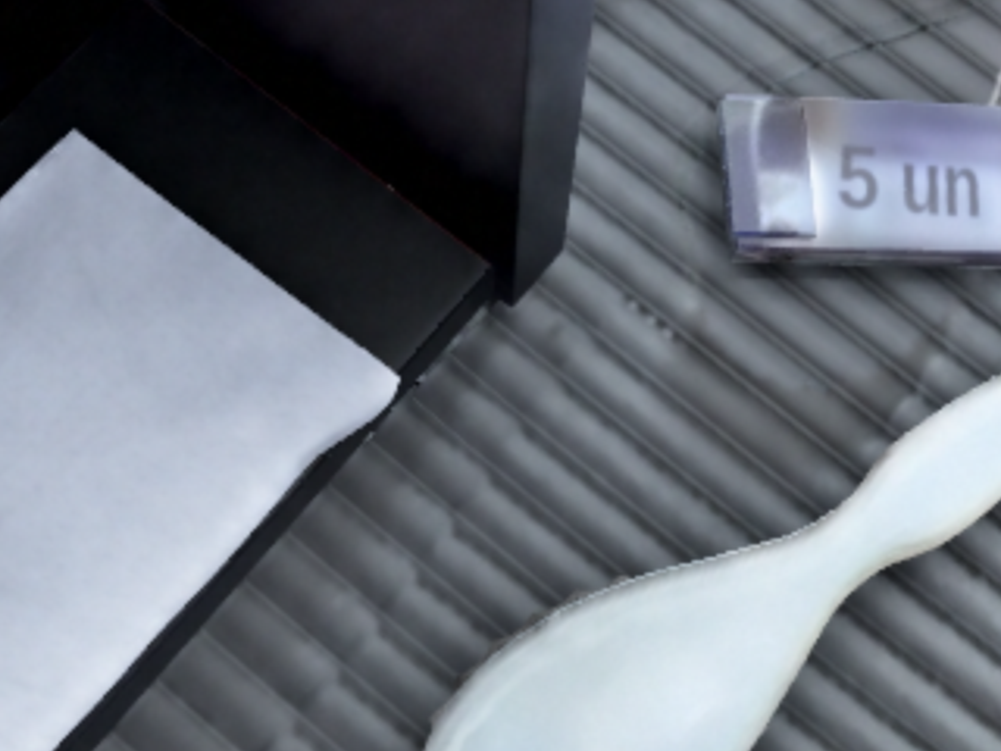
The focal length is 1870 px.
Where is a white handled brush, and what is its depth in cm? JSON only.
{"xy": [567, 743], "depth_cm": 29.4}
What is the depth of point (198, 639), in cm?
32.1
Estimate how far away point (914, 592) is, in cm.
34.2
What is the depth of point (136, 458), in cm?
31.0
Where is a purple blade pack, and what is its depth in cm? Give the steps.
Pixel: (911, 189)
Edges: (867, 265), (871, 100)
Size in the image = sqrt((871 - 867)**2 + (265 - 100)**2) = 165 px
True size ~ 3.2 cm
Depth = focal length * true size / size in the image = 1870 * 3.2 / 165 = 36.3 cm
